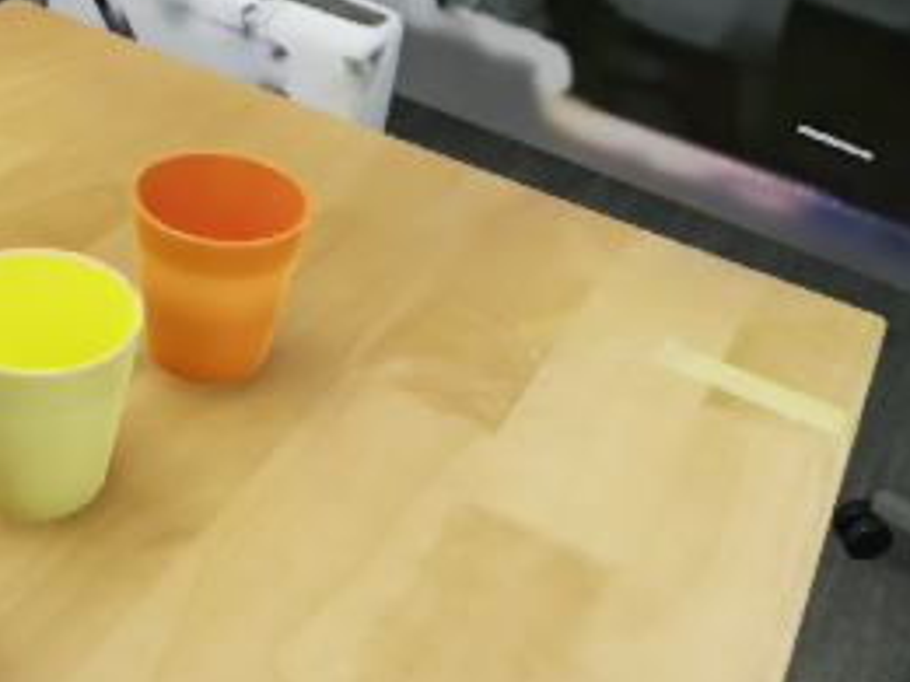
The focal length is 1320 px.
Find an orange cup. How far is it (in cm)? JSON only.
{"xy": [239, 264], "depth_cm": 54.1}
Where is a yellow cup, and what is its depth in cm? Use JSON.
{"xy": [33, 421], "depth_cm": 46.6}
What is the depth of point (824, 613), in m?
1.612
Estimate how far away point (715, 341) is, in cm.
68.5
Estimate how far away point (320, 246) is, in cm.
69.8
